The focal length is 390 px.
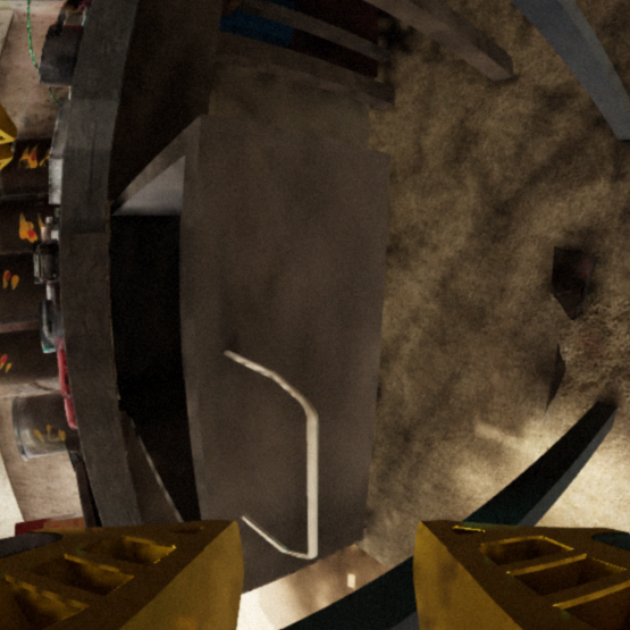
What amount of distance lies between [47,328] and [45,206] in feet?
1.042

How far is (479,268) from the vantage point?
0.774 meters

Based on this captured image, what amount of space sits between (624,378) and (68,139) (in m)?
0.807

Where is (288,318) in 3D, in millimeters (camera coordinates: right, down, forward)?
(-9, 1, 134)

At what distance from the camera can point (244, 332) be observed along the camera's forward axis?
124 mm

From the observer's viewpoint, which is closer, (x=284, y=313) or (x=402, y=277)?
(x=284, y=313)

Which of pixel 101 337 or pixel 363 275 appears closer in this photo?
pixel 363 275

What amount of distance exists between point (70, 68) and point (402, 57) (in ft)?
2.990

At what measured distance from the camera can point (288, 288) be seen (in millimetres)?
132

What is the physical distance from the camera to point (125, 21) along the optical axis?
0.647 feet

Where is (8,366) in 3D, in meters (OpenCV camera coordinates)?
(-0.498, 0.077, 0.493)

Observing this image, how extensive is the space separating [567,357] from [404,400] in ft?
1.489

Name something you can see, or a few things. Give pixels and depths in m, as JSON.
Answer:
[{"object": "dark rectangular panel", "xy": [280, 320], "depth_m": 0.132}]

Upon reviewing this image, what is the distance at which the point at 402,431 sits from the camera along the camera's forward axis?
991mm

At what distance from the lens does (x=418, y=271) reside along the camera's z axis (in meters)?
0.915

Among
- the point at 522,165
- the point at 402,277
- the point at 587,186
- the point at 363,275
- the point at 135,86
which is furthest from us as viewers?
the point at 402,277

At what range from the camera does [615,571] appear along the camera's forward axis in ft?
0.085

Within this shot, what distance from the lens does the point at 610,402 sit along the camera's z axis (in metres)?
0.547
